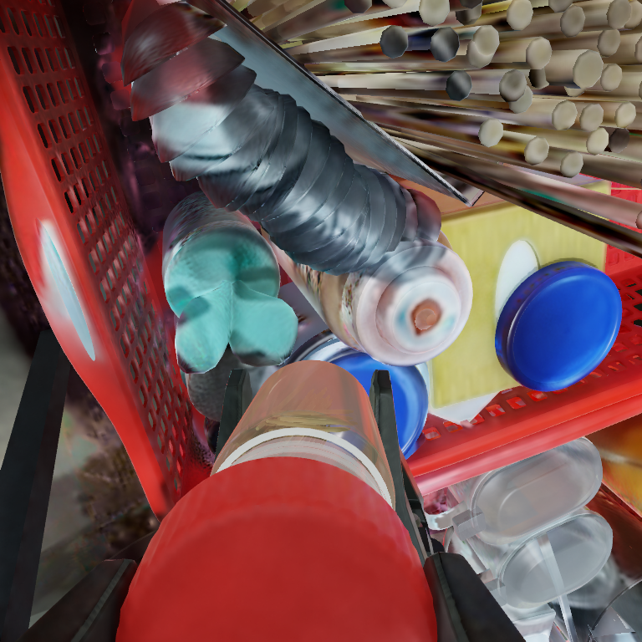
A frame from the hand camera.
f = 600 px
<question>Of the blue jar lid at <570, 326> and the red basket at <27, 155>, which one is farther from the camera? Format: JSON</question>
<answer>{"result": "blue jar lid"}</answer>
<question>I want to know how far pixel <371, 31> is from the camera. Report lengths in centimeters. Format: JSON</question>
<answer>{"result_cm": 12.4}</answer>
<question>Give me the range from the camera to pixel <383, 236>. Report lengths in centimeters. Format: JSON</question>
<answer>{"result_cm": 24.0}</answer>
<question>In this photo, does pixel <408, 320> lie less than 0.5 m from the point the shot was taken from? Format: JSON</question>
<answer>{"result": true}</answer>
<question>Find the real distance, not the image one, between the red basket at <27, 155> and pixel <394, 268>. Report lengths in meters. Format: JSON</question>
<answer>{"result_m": 0.151}</answer>
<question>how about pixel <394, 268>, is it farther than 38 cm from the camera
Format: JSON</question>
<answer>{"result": false}</answer>
